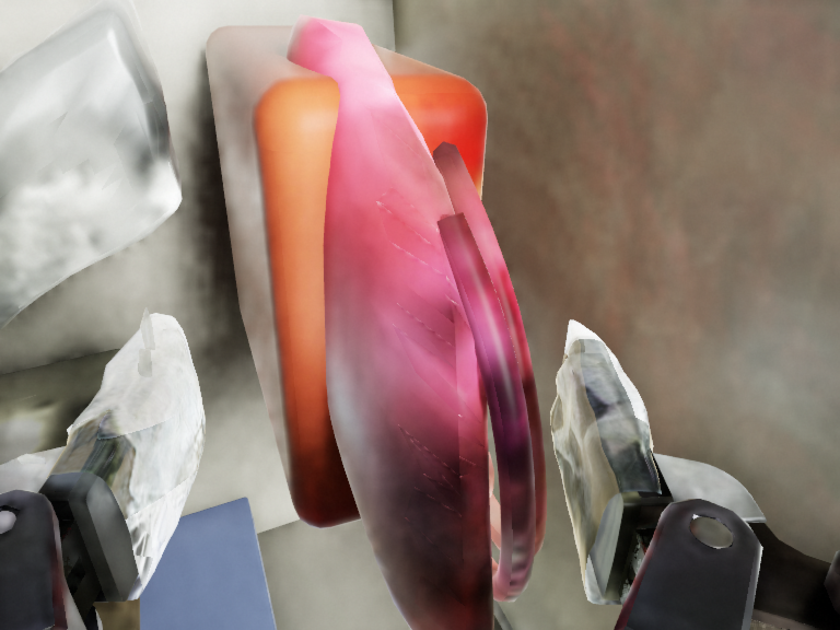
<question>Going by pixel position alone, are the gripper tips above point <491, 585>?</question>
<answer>yes</answer>
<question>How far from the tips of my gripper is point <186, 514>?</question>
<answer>about 21.3 cm</answer>
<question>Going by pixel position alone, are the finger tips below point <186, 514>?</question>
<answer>no</answer>
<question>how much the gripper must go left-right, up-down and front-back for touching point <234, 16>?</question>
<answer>left 5.3 cm, up 5.7 cm and forward 12.1 cm</answer>
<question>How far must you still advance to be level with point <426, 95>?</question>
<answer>about 1.3 cm</answer>
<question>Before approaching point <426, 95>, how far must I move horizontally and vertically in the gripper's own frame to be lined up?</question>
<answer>right 0.9 cm and up 5.2 cm</answer>
